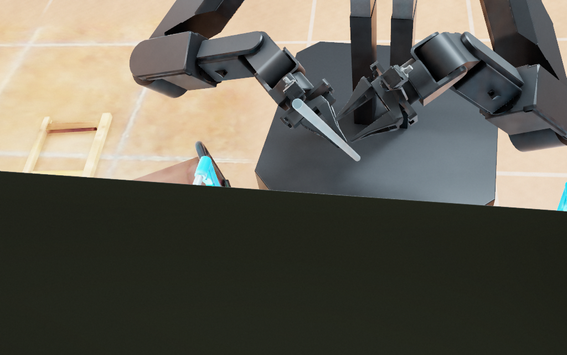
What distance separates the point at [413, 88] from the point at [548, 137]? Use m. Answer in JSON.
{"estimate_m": 0.32}
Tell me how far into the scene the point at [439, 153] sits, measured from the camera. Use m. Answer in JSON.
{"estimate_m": 1.51}
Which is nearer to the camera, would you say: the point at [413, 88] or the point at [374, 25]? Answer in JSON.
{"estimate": "point at [413, 88]"}
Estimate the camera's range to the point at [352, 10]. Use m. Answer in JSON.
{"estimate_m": 1.34}
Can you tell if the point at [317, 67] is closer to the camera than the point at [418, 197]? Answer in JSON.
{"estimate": false}
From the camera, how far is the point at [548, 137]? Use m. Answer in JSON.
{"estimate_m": 1.03}
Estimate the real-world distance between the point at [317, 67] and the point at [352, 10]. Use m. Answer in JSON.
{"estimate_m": 0.45}
